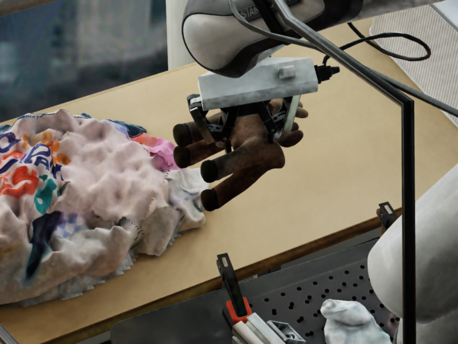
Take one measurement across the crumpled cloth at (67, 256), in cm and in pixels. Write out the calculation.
Real size ≈ 13.8 cm
Edge pixels: (57, 202), (75, 296)
Apparent size = √((75 − 57)² + (296 − 202)²) = 96 px
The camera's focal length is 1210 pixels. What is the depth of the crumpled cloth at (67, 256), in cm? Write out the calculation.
Distance = focal length × real size ÷ apparent size = 1210 × 13.8 ÷ 96 = 173.9 cm
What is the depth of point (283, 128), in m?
1.517
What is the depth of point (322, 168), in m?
1.916
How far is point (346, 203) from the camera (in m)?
1.862
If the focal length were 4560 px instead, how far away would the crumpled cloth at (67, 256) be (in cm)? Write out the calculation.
Distance = focal length × real size ÷ apparent size = 4560 × 13.8 ÷ 96 = 655.5 cm
